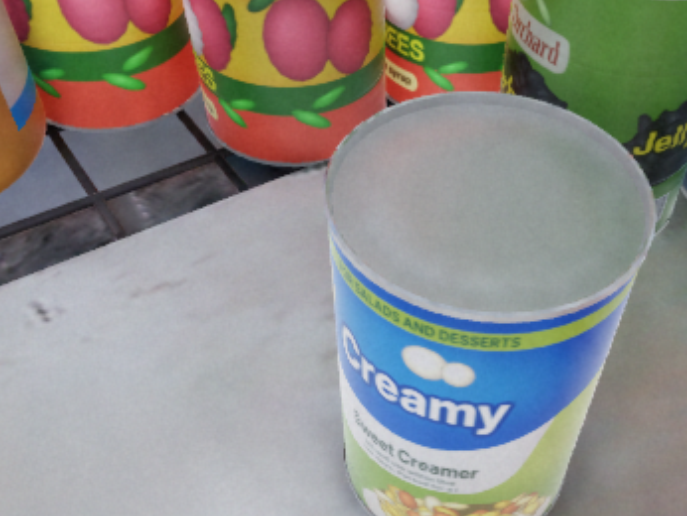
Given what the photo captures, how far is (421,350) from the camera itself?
16.8 cm

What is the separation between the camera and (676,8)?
0.806 feet

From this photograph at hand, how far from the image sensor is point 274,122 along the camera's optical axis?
0.352m

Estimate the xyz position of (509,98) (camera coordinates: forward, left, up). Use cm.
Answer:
(20.3, -4.3, 4.0)

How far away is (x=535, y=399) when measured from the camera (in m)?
0.177

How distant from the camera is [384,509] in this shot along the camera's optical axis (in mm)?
232

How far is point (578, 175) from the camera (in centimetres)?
18.4

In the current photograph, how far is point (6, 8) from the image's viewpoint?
35.6cm

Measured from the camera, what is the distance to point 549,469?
210 millimetres

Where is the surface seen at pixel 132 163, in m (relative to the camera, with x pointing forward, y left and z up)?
(0.823, 0.198, 0.087)

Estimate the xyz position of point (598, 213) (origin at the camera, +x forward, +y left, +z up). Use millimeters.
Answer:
(175, -58, 10)

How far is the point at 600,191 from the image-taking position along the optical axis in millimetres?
180
